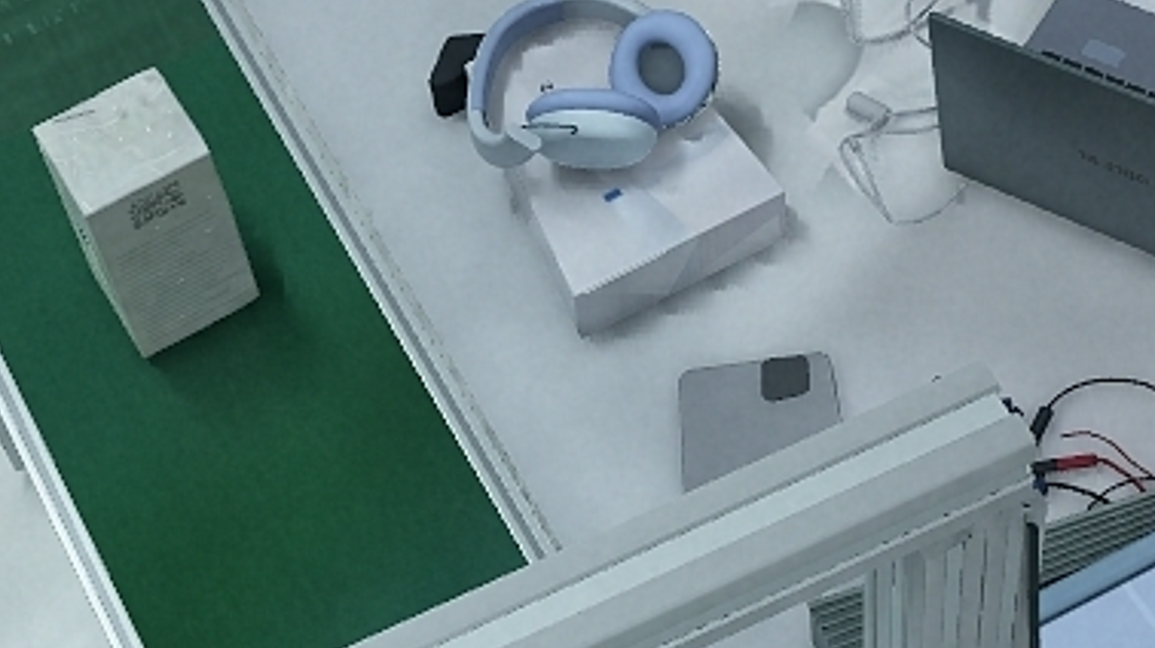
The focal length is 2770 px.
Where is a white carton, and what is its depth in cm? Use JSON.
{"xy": [676, 212], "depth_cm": 223.3}
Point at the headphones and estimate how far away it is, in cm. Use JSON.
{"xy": [640, 99], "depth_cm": 219.2}
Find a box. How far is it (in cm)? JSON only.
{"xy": [126, 203], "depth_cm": 184.8}
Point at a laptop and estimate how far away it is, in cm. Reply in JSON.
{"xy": [1144, 111], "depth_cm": 202.3}
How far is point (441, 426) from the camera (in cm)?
192.5
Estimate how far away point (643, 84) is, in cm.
226.5
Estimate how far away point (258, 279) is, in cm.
200.6
